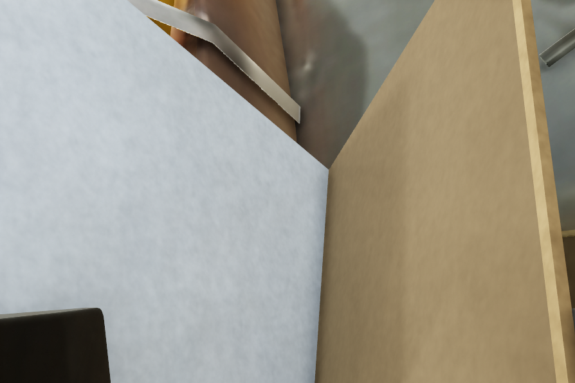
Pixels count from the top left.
Q: State the gripper-frame displacement from the fingertips to the point at (x=182, y=0).
A: left: 6.4 centimeters; up: 4.9 centimeters; forward: 23.3 centimeters
Q: Need the vertical delta between the gripper's pointing axis and the point at (x=489, y=199) in end-effector coordinates.
A: up: 1.6 centimeters
Q: In the photo, does the point at (x=489, y=199) appear to the left of the hand?
A: nope
Q: Find how much the point at (x=352, y=84) is above or below the end effector axis, per the wrist camera.
A: up: 1.3 centimeters
